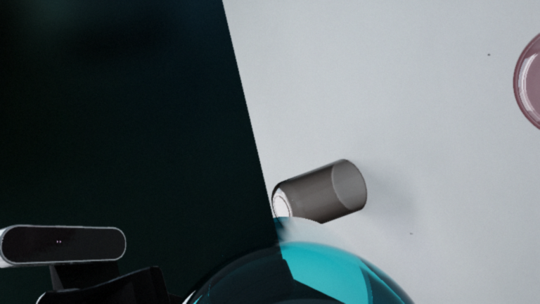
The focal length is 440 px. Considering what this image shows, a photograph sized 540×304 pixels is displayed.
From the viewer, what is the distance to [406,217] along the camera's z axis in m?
0.48

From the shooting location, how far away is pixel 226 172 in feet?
6.26

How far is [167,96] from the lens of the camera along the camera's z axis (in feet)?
5.78

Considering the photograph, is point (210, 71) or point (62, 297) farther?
point (210, 71)

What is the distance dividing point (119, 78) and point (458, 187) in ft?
4.91

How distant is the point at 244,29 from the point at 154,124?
3.718 ft

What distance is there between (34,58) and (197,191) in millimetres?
779

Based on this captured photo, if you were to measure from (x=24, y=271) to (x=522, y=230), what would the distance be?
1.64 metres

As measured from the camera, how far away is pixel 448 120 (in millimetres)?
404

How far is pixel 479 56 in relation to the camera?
361 millimetres

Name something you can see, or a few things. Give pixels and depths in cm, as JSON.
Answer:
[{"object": "grey clear cup", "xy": [309, 190], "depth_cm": 49.9}]

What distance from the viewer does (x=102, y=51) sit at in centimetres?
163.3

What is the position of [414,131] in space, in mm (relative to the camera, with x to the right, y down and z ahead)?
(146, -21, 443)

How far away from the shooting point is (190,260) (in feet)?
6.07

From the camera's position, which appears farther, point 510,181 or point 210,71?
point 210,71

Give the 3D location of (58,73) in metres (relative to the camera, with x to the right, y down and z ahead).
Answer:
(-0.756, -0.281, 1.566)

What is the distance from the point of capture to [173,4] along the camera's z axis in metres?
1.75

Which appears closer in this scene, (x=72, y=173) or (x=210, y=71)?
(x=72, y=173)
